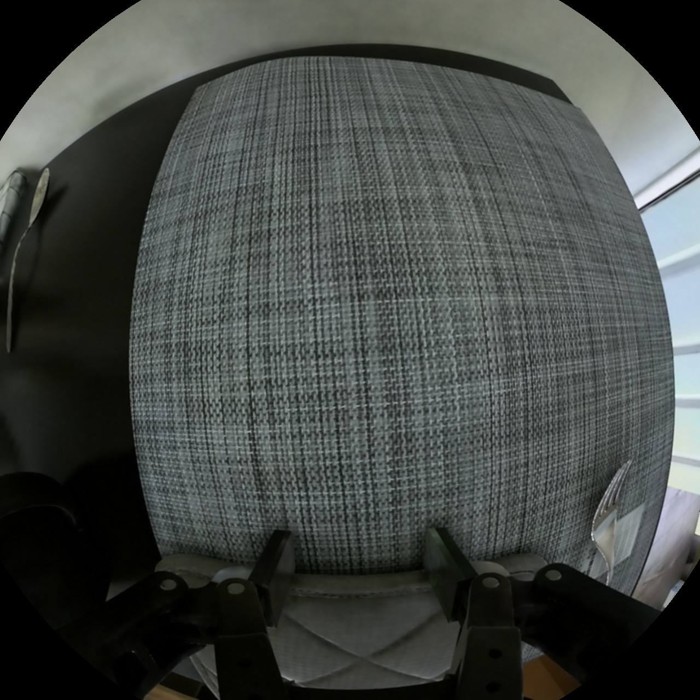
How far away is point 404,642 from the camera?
0.253 feet

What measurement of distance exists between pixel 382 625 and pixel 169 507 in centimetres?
11.0

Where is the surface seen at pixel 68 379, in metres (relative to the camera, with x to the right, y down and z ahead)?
(-0.167, 0.018, 0.106)

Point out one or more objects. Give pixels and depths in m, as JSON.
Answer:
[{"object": "silver fork", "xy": [605, 528], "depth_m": 0.089}]

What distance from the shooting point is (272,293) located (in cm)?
10.7

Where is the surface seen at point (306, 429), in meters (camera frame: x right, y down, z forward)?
(-0.016, 0.030, 0.101)

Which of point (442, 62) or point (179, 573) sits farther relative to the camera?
point (442, 62)

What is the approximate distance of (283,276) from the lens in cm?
10.8

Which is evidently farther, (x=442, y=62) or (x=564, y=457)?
(x=442, y=62)

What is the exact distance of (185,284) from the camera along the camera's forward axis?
0.355ft

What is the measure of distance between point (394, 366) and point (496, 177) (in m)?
0.113

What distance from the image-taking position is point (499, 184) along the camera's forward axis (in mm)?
113

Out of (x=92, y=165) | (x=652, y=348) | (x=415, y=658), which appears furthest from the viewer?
(x=92, y=165)

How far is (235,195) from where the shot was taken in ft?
0.367

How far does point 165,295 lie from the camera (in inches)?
4.25

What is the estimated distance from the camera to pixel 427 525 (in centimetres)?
9.7

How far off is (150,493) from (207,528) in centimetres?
3.4

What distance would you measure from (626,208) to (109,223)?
0.347m
